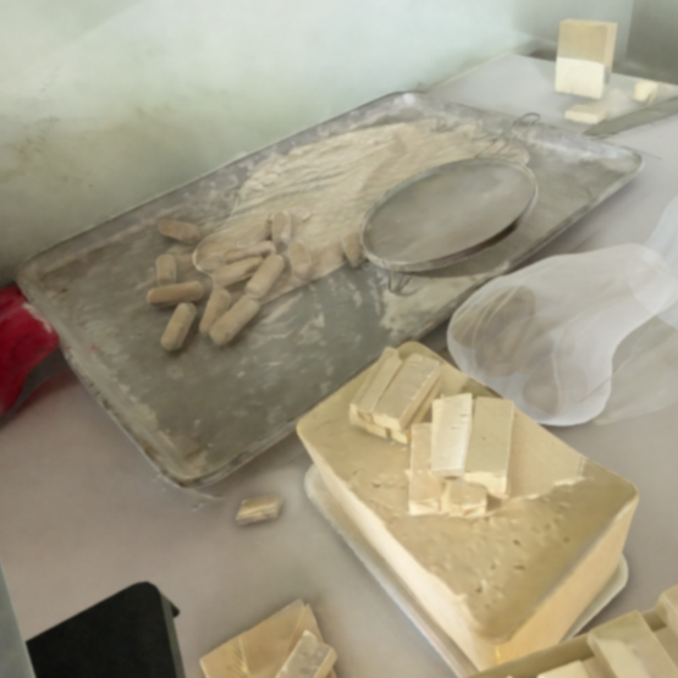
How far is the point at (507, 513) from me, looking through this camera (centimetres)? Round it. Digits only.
30

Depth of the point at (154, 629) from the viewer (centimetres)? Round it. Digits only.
14

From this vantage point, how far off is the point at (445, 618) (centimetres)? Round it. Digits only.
30

